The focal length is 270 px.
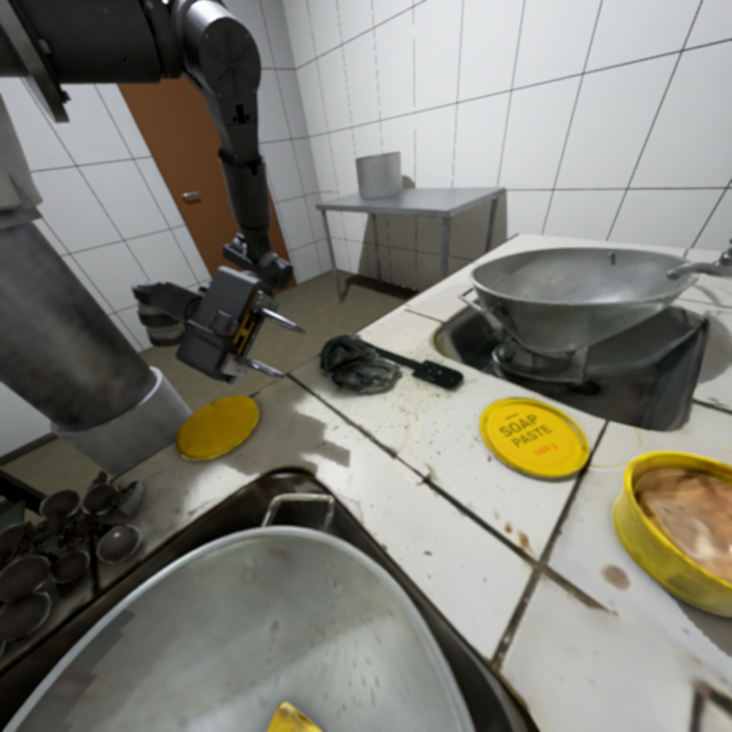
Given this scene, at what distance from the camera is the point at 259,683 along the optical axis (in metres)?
0.28

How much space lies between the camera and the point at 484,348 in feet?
2.40

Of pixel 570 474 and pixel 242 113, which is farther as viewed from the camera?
pixel 242 113

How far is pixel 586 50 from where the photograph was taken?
1.22 metres

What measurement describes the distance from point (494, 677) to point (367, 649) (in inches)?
4.40

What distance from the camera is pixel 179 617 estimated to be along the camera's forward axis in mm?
263

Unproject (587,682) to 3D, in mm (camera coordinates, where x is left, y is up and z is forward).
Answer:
(-163, -233, 202)

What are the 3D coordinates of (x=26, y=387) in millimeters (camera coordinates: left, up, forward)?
(490, -31, 396)

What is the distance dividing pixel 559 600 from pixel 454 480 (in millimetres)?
129

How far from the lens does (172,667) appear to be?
257 mm

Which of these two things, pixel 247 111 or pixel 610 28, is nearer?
pixel 247 111

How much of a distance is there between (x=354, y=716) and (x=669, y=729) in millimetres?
237

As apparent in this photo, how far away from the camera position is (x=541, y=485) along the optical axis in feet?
1.03

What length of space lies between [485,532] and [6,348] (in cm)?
63.2

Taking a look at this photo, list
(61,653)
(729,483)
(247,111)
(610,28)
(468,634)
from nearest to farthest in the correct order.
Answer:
(468,634) < (729,483) < (61,653) < (247,111) < (610,28)

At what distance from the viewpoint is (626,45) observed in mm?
1143

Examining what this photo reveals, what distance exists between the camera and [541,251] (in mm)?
642
